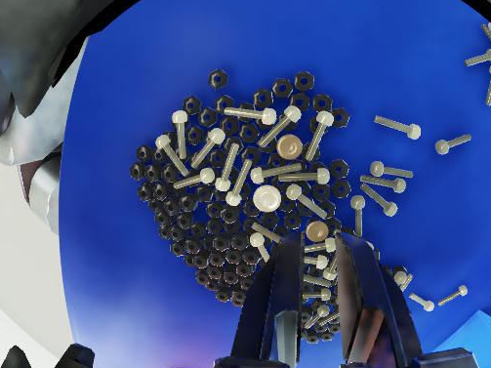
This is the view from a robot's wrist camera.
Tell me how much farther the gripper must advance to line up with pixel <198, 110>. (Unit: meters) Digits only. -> 0.011
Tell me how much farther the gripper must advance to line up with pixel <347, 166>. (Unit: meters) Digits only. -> 0.010
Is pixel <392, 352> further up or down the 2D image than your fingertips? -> down
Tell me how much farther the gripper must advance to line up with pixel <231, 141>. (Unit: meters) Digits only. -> 0.010
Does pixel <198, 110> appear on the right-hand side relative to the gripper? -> no
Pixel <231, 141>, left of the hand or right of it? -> left
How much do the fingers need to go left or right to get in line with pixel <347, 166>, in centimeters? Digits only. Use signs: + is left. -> -1.1
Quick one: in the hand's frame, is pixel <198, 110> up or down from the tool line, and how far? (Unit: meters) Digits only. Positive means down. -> -0.052
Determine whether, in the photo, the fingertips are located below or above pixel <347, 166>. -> below
